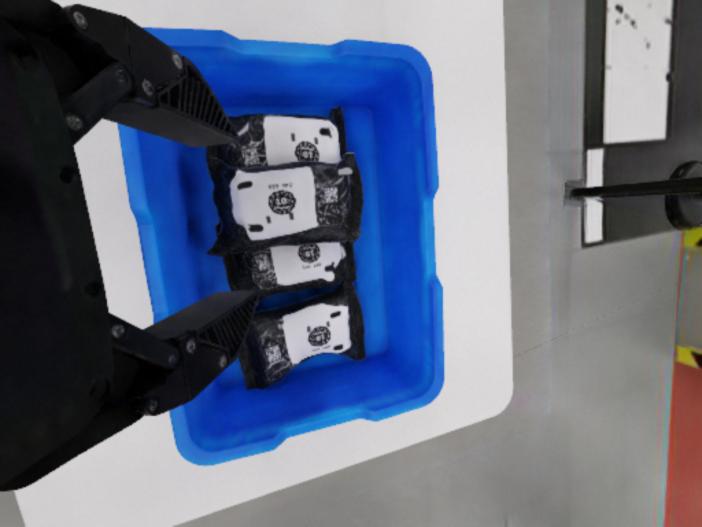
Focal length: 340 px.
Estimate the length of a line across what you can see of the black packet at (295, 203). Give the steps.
True span ≈ 12.7 cm
Opposite edges: (215, 207), (363, 201)
Span in pixels = √((363 − 215)² + (207 − 201)²) = 148 px
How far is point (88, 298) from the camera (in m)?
0.072
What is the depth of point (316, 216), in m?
0.285
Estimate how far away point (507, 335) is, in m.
0.492
